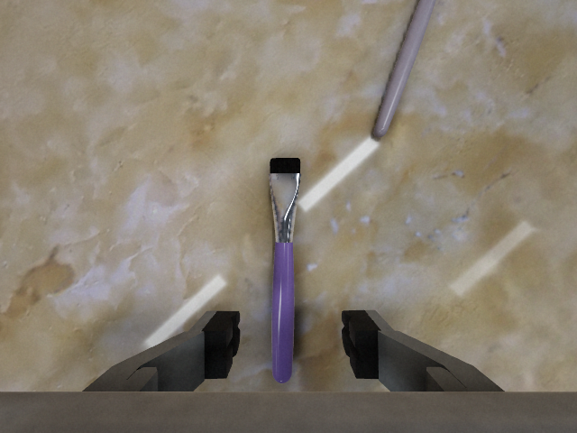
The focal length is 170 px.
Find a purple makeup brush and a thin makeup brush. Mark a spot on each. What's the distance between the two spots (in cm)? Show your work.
Purple makeup brush: at (283, 339), depth ≈ 10.3 cm
Thin makeup brush: at (395, 82), depth ≈ 11.0 cm
Offset across the image ≈ 17.5 cm
Depth offset = 11.0 - 10.3 = 0.7 cm
Straight-line distance = √(offset across the image² + depth offset²) = √(17.5² + 0.7²) = 17.5 cm
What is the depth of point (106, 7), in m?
0.122
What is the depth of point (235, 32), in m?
0.120
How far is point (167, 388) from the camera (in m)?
0.053
